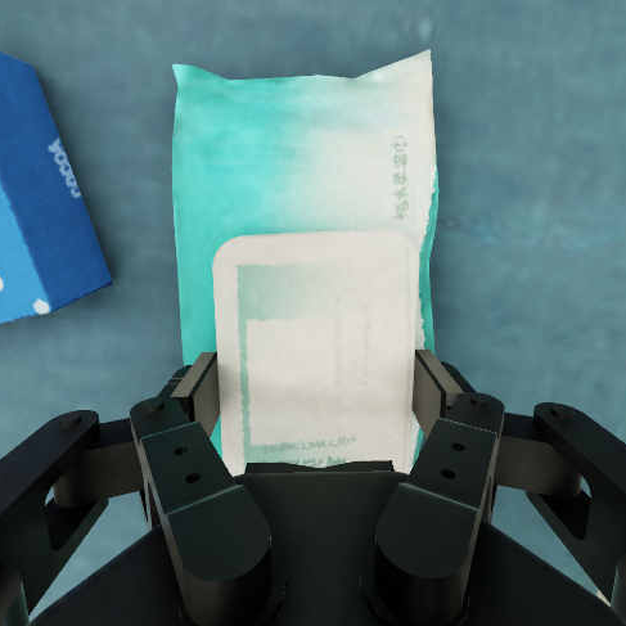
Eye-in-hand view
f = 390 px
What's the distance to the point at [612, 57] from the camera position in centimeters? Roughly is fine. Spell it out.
Fifteen centimetres
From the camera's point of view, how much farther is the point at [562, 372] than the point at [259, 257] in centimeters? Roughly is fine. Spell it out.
Six centimetres
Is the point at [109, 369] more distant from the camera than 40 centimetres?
Nope
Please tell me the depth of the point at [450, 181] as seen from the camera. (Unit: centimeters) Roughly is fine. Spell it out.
Seventeen centimetres
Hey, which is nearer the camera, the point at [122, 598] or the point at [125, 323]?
The point at [122, 598]
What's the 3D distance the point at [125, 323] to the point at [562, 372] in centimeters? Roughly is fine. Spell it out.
Twenty-one centimetres
